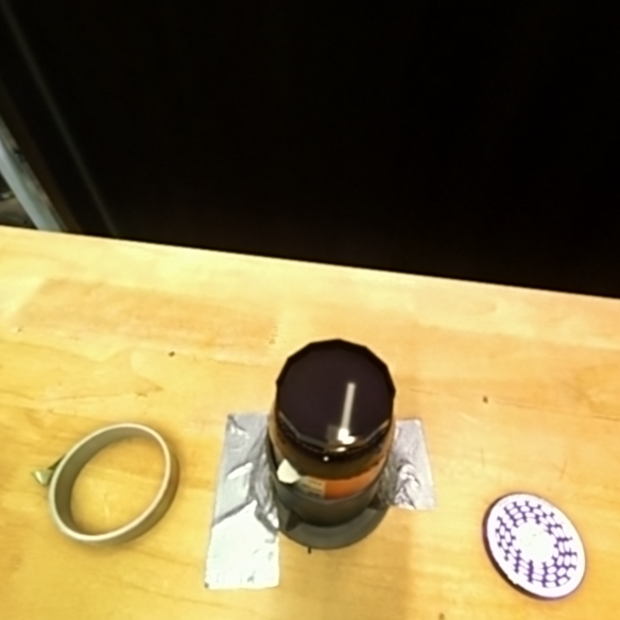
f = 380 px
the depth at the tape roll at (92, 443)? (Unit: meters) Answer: Somewhere near 0.288 meters.
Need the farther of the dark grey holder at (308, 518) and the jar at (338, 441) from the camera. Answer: The dark grey holder, by depth.
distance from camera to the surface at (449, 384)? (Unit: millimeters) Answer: 336 millimeters from the camera.
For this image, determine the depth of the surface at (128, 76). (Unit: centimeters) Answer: Roughly 60.4 centimeters.
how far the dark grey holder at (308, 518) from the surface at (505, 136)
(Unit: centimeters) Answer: 57.6 centimeters or so.
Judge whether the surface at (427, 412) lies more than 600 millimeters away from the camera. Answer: no
